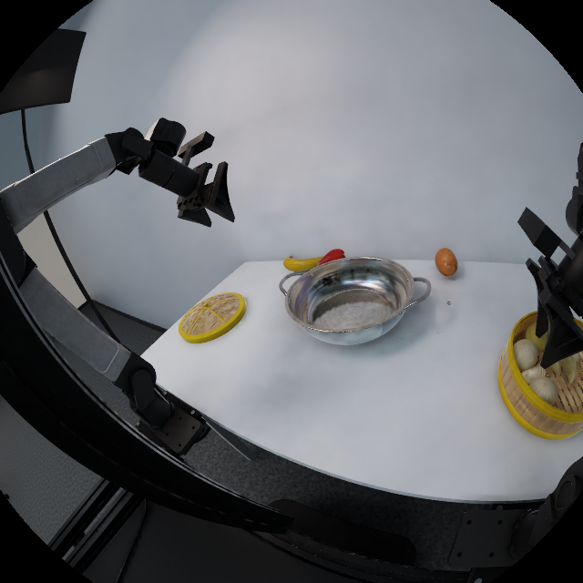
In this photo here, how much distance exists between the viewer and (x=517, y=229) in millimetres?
434

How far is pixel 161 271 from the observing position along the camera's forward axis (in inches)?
57.65

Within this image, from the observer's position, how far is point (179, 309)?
5.419 feet

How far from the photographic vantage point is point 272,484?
0.836m

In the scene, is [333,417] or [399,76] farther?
[399,76]

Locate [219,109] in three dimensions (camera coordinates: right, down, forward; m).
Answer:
(-0.243, -0.618, 0.639)

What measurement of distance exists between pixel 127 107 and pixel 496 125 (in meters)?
1.500

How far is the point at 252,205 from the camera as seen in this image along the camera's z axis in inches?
32.47

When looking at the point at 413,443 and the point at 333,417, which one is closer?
the point at 413,443

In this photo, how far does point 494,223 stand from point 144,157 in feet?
2.589

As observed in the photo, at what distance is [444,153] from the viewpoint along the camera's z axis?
44.6cm

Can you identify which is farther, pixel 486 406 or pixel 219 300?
pixel 219 300

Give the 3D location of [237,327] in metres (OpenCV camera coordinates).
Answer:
(-0.141, 0.093, 0.615)

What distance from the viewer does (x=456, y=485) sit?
18.2cm

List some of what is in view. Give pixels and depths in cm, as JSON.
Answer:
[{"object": "yellow-rimmed bamboo lid", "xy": [202, 322], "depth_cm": 62.6}, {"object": "silver pot", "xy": [370, 310], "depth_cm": 52.4}]

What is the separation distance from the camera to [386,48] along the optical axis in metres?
0.342

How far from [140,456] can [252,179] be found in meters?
0.821

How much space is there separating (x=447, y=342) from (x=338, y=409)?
0.237m
